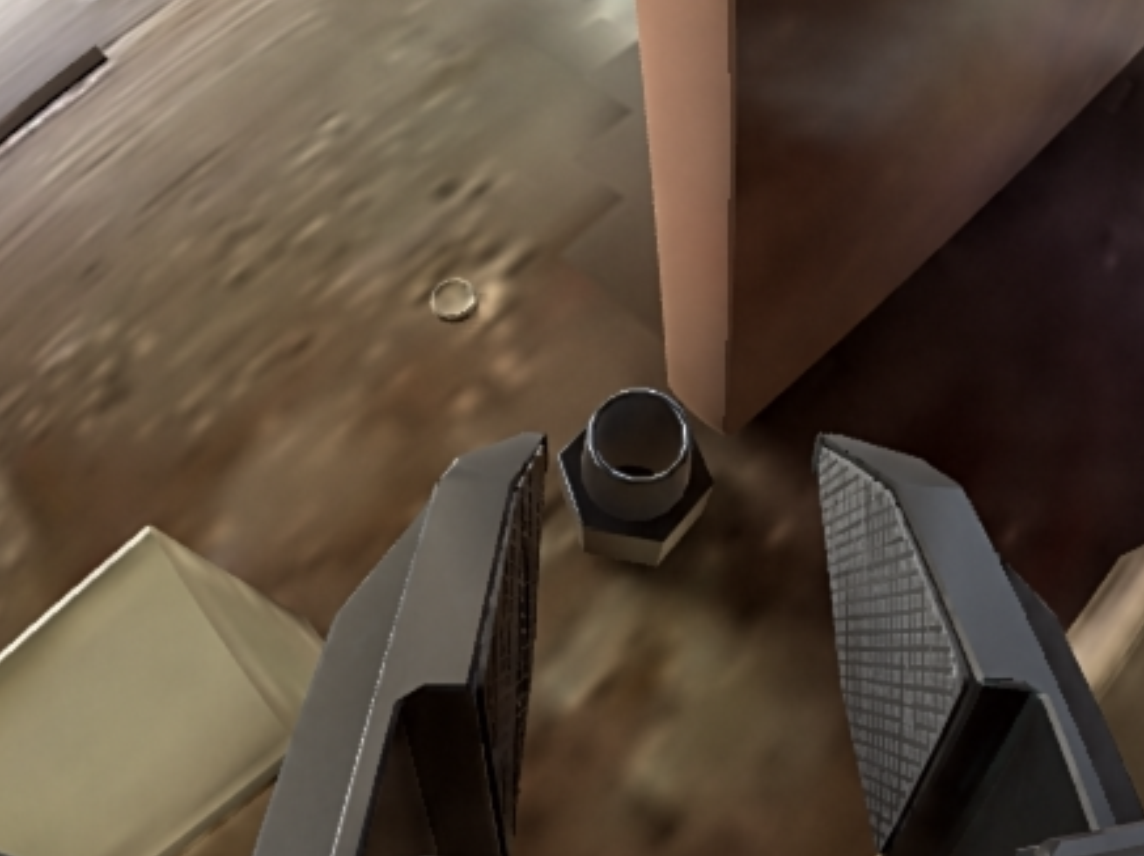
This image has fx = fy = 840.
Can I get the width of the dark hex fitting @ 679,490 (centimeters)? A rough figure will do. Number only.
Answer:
2
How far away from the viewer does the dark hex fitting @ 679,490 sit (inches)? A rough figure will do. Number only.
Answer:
5
